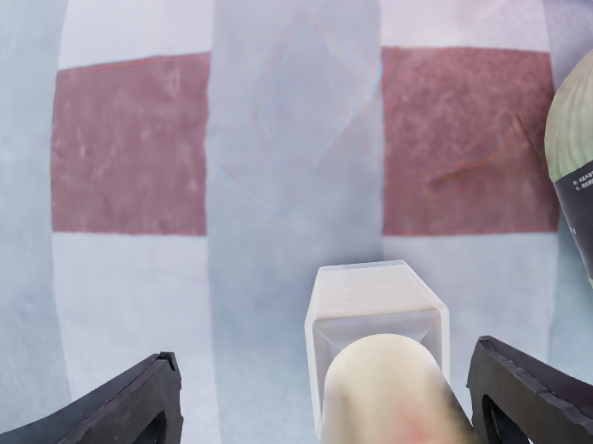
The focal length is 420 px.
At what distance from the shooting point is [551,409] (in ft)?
0.167

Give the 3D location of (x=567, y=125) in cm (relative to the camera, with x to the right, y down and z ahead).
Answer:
(7.6, -2.6, 9.9)

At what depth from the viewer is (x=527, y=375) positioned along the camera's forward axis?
0.203ft

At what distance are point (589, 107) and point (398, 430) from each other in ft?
0.316

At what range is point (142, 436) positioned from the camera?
8.1 centimetres

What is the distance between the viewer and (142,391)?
2.92 inches

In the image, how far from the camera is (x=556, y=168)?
10.8 centimetres

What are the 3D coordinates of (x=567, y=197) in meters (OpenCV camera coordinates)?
(0.082, -0.006, 0.109)

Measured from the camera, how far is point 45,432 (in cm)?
5.2

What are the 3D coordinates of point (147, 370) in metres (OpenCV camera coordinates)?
(-0.032, 0.032, 0.082)

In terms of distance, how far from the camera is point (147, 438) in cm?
8.1

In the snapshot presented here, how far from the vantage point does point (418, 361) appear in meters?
0.070

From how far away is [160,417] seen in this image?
0.083 metres
